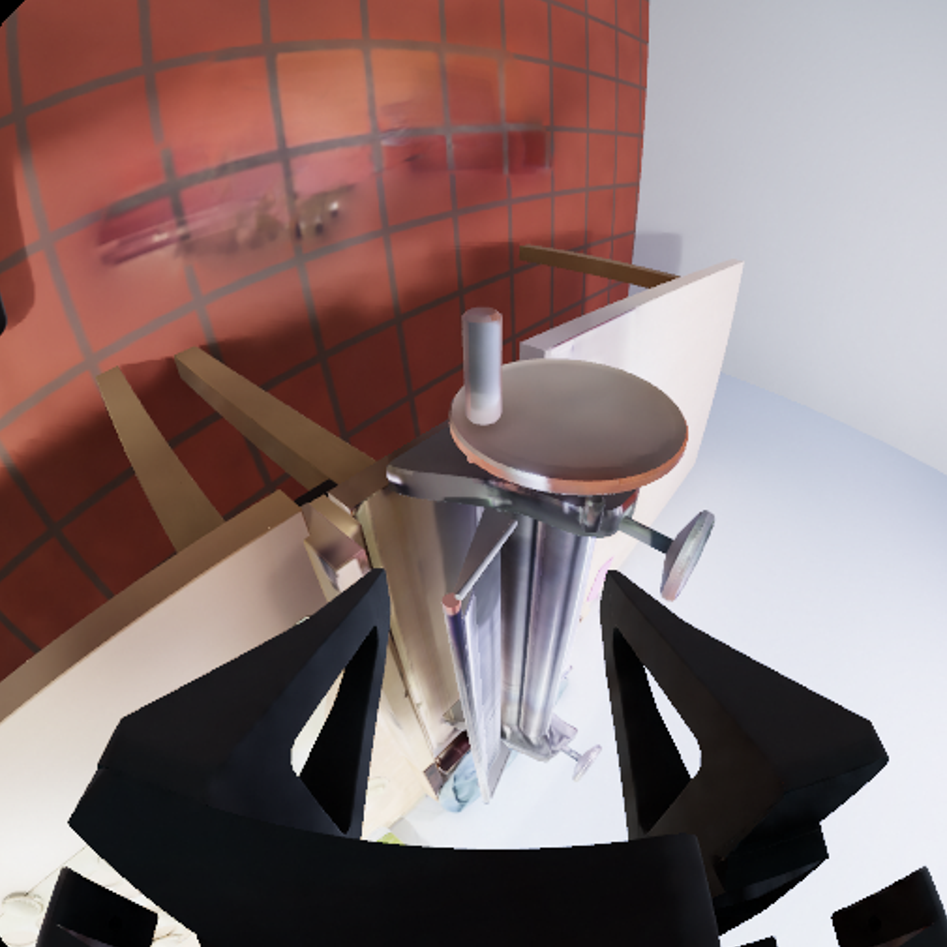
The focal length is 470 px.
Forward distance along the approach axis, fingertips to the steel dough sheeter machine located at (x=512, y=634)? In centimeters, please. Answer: 24
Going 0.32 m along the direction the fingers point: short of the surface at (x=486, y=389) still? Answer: no
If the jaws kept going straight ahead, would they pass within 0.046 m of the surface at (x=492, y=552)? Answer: no
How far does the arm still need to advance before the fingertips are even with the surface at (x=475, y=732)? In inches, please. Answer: 5
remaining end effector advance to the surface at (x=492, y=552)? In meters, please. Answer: 0.14
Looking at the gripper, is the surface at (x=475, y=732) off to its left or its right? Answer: left
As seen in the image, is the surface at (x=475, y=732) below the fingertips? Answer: yes
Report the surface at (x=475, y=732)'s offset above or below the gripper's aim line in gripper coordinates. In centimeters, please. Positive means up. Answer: -30
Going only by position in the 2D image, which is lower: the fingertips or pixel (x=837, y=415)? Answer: the fingertips
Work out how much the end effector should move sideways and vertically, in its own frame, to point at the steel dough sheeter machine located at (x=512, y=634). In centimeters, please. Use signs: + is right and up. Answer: 2, -29
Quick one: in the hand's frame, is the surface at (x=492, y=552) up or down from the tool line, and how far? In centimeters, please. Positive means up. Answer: -10
